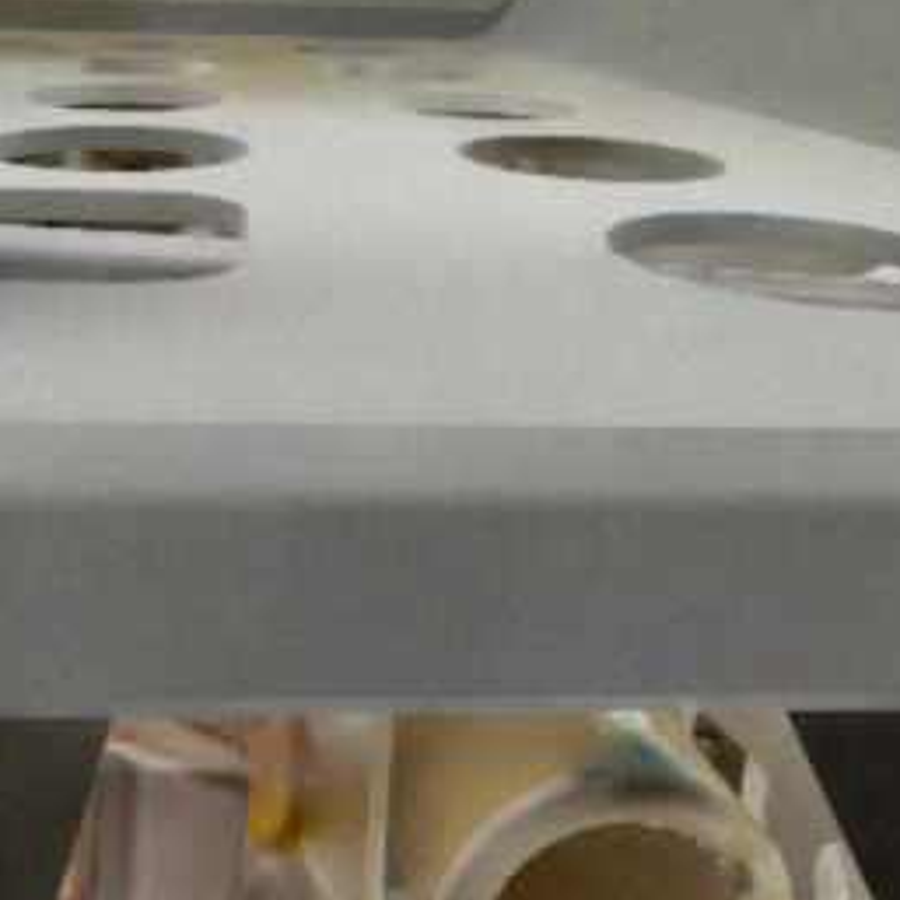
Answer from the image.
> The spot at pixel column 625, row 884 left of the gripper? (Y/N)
N
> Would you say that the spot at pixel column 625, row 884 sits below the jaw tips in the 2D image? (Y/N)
Y
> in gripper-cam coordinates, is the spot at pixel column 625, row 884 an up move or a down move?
down
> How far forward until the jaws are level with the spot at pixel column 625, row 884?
about 10 mm
